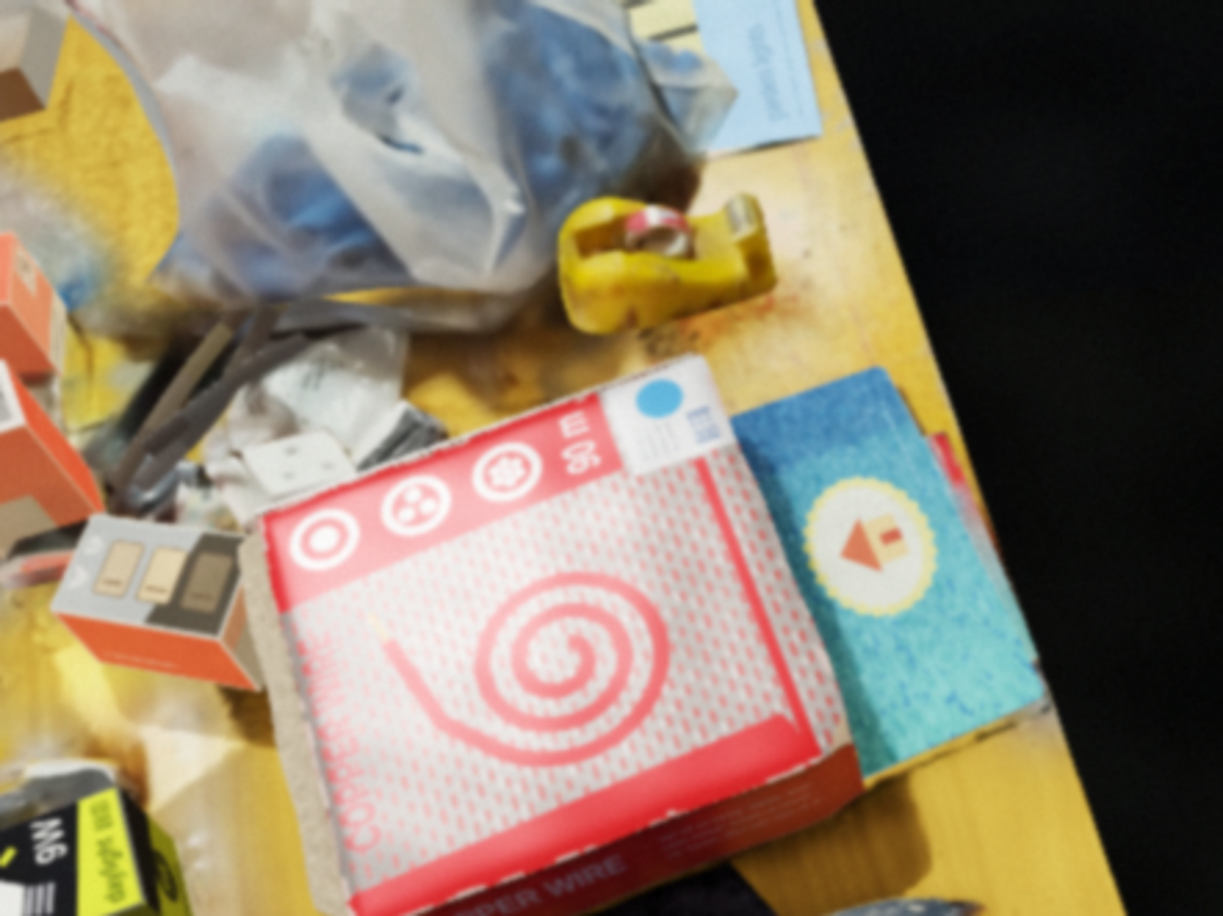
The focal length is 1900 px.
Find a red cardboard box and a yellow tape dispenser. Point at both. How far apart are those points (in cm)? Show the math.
Red cardboard box: at (676, 715), depth ≈ 79.4 cm
Yellow tape dispenser: at (615, 269), depth ≈ 93.1 cm
Gap in the image plane ≈ 21.9 cm
Depth gap = 93.1 - 79.4 = 13.7 cm
Distance = √(gap in the image plane² + depth gap²) = √(21.9² + 13.7²) = 25.8 cm
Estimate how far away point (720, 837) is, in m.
0.805
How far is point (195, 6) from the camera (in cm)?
89.1
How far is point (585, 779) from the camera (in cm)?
78.6
